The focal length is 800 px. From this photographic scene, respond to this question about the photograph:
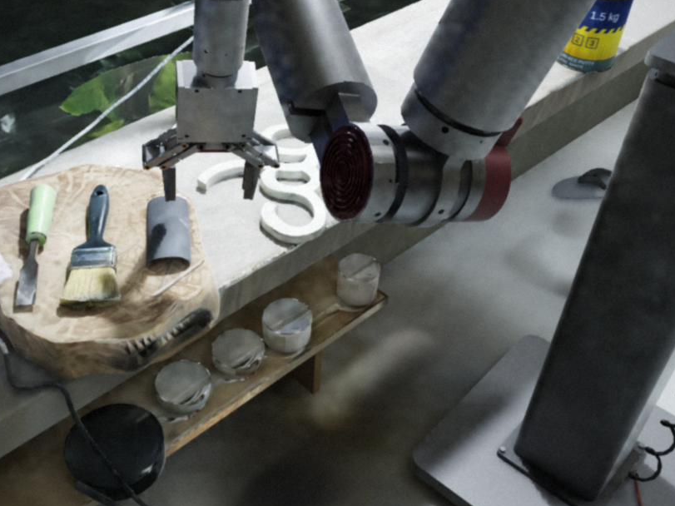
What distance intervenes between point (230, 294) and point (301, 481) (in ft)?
1.731

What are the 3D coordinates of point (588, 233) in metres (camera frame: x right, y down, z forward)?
(0.613, -0.047, 1.976)

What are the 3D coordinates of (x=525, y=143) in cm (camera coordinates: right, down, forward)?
(47.9, -27.9, 205.8)

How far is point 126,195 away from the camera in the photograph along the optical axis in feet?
3.366

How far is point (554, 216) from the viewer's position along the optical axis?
2017mm

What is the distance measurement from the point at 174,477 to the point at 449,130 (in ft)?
3.427

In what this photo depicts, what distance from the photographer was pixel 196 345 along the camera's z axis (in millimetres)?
1187

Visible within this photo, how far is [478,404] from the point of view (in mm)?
1501

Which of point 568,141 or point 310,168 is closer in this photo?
point 310,168

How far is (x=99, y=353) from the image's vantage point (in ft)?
2.795

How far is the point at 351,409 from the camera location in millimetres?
1539

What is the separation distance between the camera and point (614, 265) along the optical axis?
1.071 metres

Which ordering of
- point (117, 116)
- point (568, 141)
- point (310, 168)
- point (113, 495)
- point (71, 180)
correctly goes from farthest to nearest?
point (568, 141) → point (117, 116) → point (310, 168) → point (71, 180) → point (113, 495)

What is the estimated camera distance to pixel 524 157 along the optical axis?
2.100 metres

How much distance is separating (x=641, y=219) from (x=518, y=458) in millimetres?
565

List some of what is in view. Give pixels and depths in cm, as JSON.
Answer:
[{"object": "green handled chisel", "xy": [41, 228], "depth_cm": 93.6}, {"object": "dark blue handled paintbrush", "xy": [90, 271], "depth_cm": 89.9}, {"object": "dark grey curved sheet", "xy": [165, 240], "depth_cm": 94.2}]

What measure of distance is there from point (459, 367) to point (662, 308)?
626 millimetres
